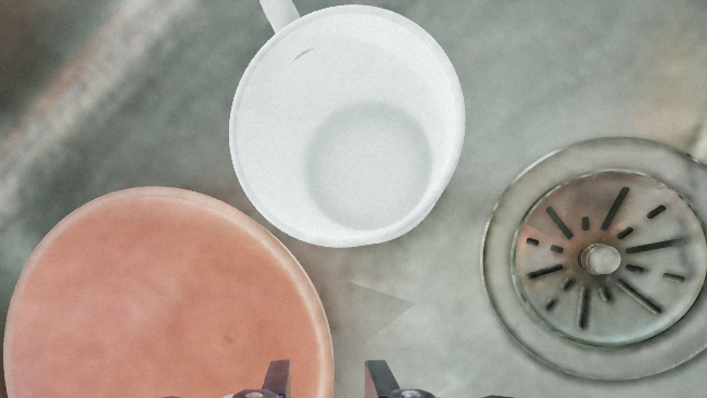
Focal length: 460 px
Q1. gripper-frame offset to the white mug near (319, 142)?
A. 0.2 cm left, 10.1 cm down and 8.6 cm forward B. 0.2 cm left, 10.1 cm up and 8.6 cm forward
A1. B. 0.2 cm left, 10.1 cm up and 8.6 cm forward

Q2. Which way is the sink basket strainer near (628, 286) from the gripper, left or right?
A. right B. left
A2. A. right

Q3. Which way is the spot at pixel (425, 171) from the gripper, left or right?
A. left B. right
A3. B. right

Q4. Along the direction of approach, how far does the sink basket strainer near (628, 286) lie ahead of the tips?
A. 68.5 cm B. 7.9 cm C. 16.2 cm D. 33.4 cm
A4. B. 7.9 cm

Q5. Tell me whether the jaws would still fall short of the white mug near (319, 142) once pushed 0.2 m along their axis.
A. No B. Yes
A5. A. No

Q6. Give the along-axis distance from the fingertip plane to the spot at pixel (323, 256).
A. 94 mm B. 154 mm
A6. A. 94 mm

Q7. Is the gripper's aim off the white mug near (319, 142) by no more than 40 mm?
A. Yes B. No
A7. B. No

